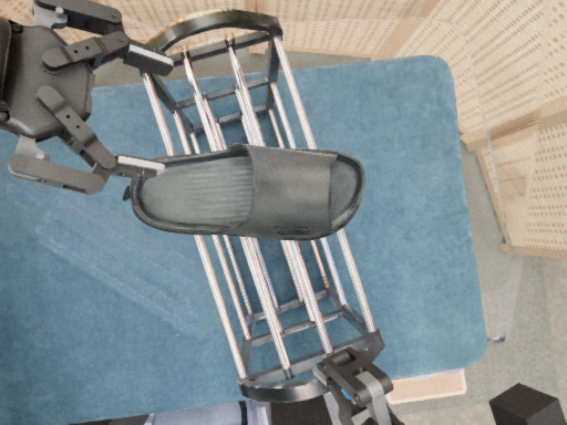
1. Which one is closer up, the shoe rack at column 264, row 379 or the spot at column 120, row 134?
shoe rack at column 264, row 379
2. What's the z-distance of the dark slide sandal at column 258, row 204 from the camera? (Unit: centimetres) Roughly is fine. Number only.
40
3. What distance separates the dark slide sandal at column 258, row 204 from the spot at column 116, row 159? (Unit: centimetres) Roughly is fine. Number only.
15
4. Compute the norm of the vector from the shoe rack at column 264, row 379 to the spot at column 328, row 113. (Unit: centimetres) Roughly is fine. Number only.
58
5. Find the distance between the spot at column 200, row 252 and the camera. (Unit: centimetres) Roughly is fine. Number only.
47
